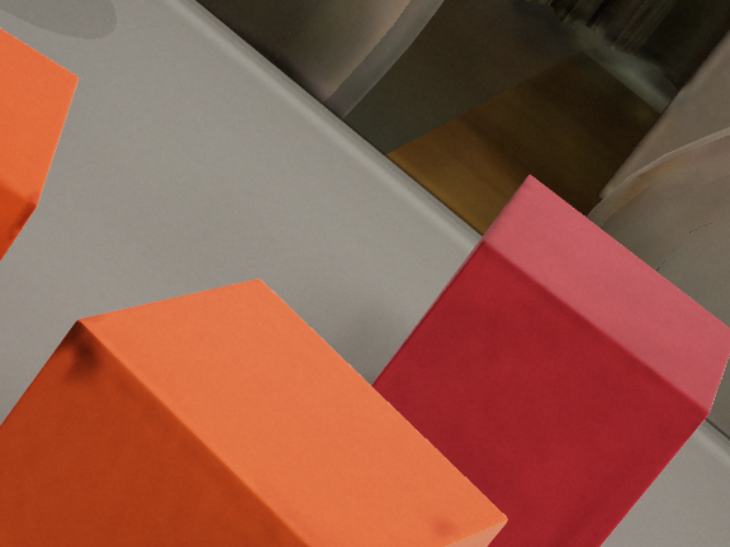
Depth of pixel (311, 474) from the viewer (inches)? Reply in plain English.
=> Pixel (311, 474) appears at a camera distance of 16.4 inches.
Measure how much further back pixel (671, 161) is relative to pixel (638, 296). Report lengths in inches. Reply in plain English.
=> Relative to the camera, pixel (671, 161) is deeper than pixel (638, 296) by 8.7 inches.
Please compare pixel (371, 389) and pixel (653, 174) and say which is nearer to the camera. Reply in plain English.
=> Of pixel (371, 389) and pixel (653, 174), the one in front from the camera's view is pixel (371, 389).
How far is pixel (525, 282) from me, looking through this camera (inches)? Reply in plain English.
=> The distance from the camera to pixel (525, 282) is 21.6 inches.
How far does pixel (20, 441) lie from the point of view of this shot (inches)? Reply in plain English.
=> The photo places pixel (20, 441) at a depth of 16.4 inches.
